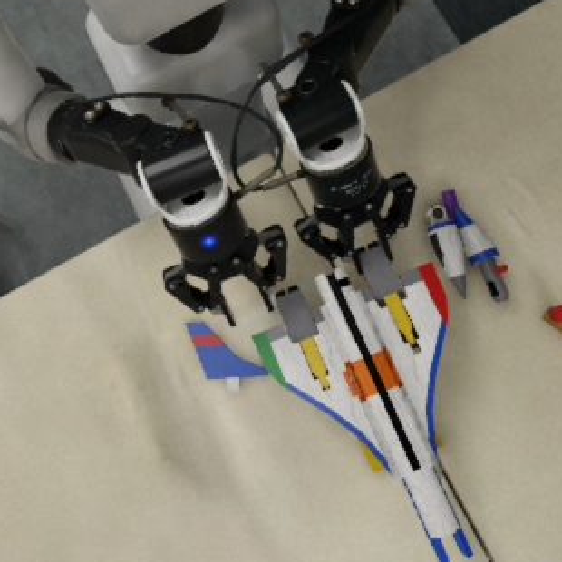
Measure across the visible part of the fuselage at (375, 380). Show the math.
Actual size ≈ 29.5 cm
Edges: (329, 275), (445, 536)
Size in pixels = √((445 − 329)² + (536 − 275)²) = 286 px
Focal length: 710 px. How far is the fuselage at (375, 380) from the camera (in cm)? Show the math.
Distance = focal length × actual size / size in pixels = 710 × 29.5 / 286 = 73.2 cm
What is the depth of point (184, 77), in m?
0.957
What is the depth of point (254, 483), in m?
0.896
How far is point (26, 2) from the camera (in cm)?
216.8
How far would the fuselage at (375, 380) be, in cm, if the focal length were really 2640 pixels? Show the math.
Distance = focal length × actual size / size in pixels = 2640 × 29.5 / 286 = 272.3 cm
